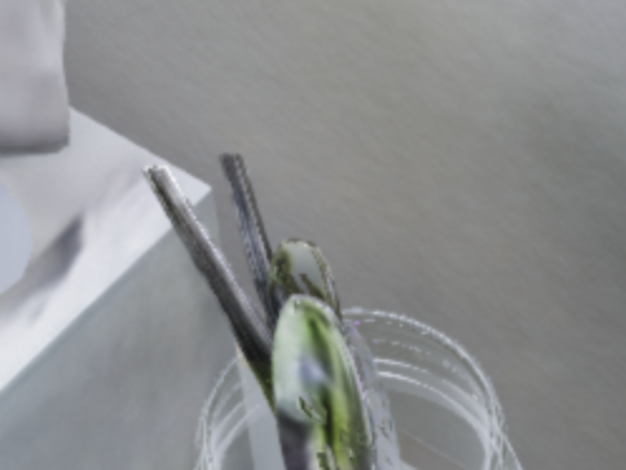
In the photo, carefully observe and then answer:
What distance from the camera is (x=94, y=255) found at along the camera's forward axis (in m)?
0.542

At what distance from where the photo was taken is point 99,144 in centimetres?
56.7

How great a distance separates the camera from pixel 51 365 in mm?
531

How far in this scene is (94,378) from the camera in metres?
0.550

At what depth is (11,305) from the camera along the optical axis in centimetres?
53.4

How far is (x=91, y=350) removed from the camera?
543 millimetres

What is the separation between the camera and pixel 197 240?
0.508 m

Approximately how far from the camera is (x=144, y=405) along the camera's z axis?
0.577m

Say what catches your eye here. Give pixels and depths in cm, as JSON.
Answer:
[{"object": "dark thin rod", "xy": [250, 219], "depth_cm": 50.8}, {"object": "tissue box", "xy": [6, 441], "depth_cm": 53.0}]
